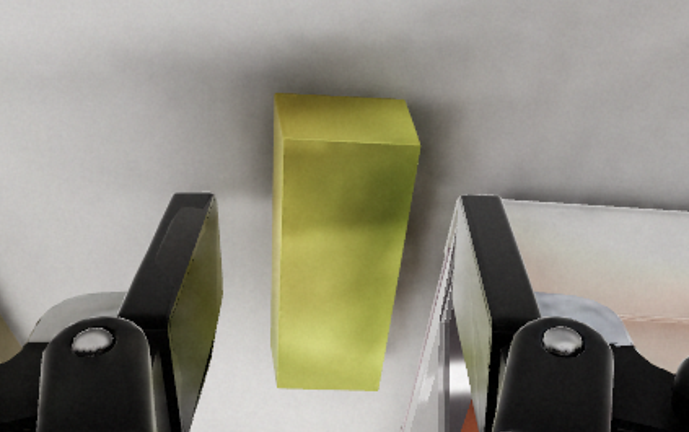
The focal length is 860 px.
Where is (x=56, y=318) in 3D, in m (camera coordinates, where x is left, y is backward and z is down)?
(0.039, -0.117, 0.014)

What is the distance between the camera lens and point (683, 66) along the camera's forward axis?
15.4 cm

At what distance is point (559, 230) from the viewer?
0.555 feet

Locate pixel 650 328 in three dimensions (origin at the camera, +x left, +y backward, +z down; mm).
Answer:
(-56, -157, 21)

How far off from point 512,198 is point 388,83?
0.04 metres

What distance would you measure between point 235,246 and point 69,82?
0.05m

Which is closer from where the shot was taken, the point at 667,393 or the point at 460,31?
the point at 667,393

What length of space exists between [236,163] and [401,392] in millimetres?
90

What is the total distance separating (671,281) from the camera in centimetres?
16.3

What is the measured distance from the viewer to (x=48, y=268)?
0.625 ft

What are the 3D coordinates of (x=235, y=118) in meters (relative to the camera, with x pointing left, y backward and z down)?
(0.020, -0.161, -0.018)

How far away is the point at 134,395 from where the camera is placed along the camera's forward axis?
9.5cm

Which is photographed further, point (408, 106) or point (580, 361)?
point (408, 106)

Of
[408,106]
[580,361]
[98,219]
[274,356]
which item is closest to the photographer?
[580,361]

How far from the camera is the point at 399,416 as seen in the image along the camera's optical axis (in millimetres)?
238

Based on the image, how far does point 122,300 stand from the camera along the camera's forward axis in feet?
0.39

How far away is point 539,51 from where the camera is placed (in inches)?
5.94

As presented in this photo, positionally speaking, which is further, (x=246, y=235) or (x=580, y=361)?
(x=246, y=235)

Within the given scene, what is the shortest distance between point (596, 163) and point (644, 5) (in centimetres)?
3.7

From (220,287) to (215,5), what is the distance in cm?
4.8

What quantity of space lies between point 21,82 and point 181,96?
0.03 metres

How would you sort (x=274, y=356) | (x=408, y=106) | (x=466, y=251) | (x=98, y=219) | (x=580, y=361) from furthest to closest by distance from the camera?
(x=274, y=356) → (x=98, y=219) → (x=408, y=106) → (x=466, y=251) → (x=580, y=361)

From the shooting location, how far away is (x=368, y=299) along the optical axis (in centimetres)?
18.0
